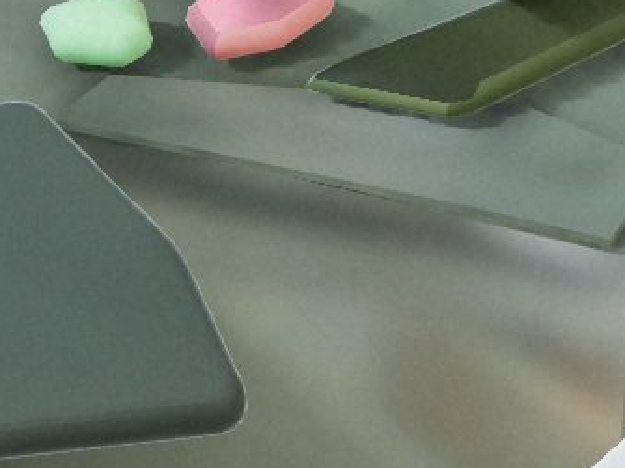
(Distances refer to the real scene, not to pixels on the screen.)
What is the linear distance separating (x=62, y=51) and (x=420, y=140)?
147 mm

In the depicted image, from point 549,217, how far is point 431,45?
0.09 meters

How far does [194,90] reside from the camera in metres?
1.85

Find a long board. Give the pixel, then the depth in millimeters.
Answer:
(573,183), 1821 millimeters

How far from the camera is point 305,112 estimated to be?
1847 mm

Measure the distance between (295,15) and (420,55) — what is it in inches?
2.23

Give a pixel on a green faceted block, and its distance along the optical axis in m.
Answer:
(94, 17), 1.849 m

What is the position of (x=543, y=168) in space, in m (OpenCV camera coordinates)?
(0.090, -0.026, 1.826)

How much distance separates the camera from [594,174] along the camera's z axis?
71.80 inches

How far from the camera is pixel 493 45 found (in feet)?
6.02

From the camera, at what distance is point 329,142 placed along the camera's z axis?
183.6 cm

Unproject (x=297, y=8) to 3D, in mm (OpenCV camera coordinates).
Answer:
(-6, -90, 1858)

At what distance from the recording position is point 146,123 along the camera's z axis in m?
1.84

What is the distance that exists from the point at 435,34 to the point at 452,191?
0.215 ft

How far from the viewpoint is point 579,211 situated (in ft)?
5.94

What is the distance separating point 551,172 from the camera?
182.5 centimetres
